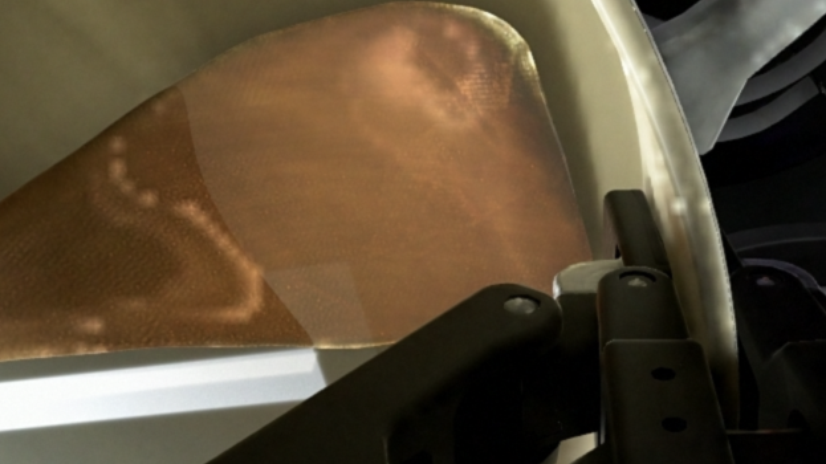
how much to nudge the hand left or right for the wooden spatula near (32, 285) Left: 13.1 centimeters.
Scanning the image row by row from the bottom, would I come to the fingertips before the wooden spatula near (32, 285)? No.
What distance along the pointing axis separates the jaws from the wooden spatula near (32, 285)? Approximately 0.5 centimeters.
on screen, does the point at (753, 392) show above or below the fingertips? Below.
